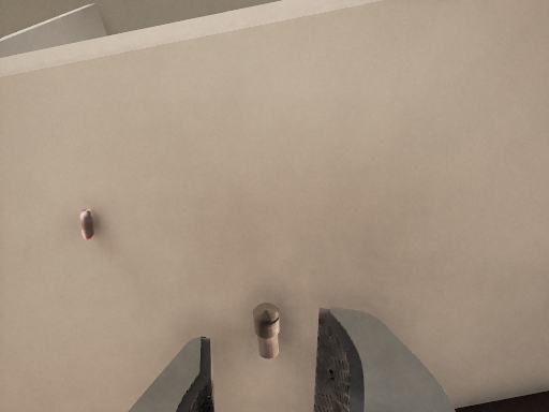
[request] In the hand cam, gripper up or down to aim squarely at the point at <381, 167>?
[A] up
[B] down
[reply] A
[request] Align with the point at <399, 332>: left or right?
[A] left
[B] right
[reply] B
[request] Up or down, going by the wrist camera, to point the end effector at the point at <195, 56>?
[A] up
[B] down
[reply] A
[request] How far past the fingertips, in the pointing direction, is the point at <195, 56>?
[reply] 1.0 cm
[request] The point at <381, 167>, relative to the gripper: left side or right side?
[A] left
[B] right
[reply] B
